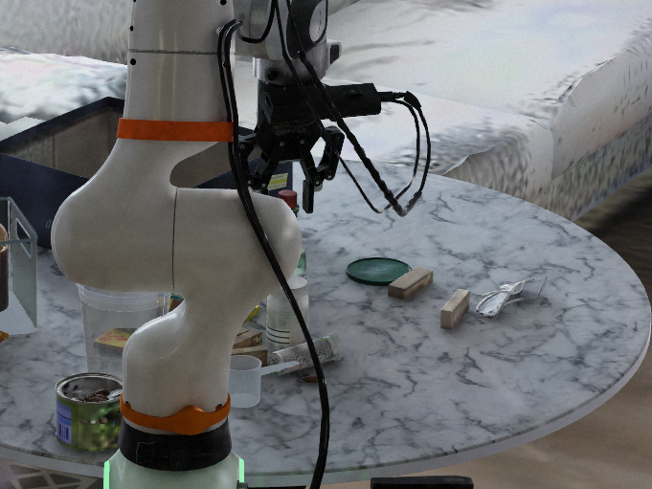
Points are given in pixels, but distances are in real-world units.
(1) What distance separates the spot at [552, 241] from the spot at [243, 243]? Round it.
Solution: 1.1 m.
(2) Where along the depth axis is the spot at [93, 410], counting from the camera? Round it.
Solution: 3.8 m.
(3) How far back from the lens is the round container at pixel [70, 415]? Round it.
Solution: 3.8 m.
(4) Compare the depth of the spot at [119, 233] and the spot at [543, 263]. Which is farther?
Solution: The spot at [543, 263].
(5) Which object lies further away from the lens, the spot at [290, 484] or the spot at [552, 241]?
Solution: The spot at [552, 241].
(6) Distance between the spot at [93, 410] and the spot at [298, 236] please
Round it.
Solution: 0.5 m.
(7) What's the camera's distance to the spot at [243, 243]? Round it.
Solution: 3.5 m.
